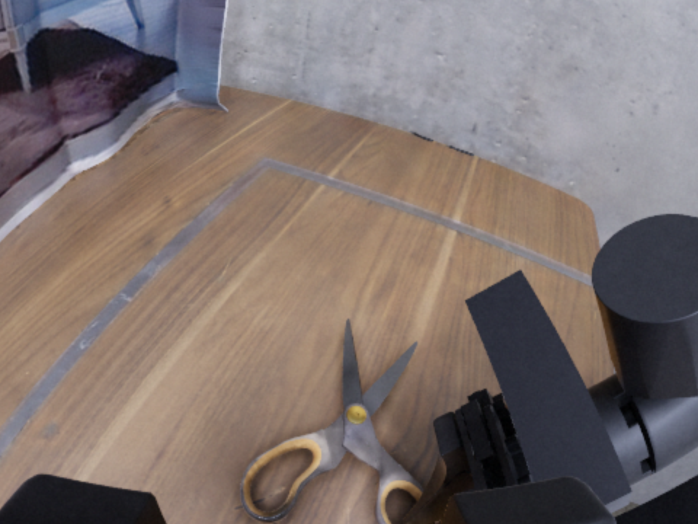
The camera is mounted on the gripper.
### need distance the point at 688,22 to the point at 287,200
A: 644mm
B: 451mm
A

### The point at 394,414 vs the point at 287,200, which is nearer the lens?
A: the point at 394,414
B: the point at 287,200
A

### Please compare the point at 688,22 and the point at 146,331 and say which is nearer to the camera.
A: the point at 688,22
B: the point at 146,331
B

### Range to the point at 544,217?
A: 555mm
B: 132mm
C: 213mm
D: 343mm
A

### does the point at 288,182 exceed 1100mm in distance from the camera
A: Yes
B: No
B

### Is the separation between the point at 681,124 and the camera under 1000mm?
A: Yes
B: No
A

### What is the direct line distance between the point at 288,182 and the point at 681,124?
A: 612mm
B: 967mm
A

